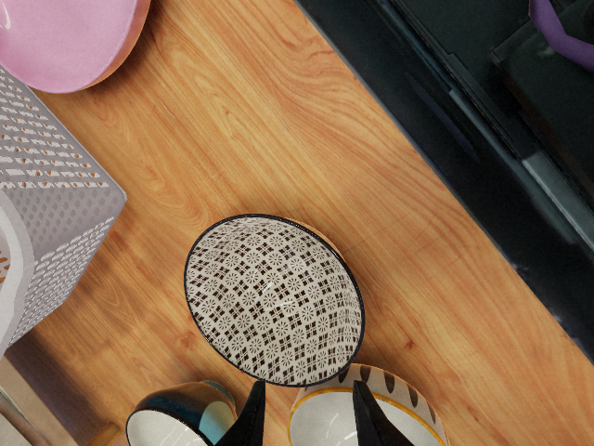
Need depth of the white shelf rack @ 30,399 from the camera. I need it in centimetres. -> approximately 34 centimetres
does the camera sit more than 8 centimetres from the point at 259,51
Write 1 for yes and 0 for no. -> 1
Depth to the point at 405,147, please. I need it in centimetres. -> approximately 17 centimetres
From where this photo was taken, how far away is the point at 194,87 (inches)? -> approximately 8 inches
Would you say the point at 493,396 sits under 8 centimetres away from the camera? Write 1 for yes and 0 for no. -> 0
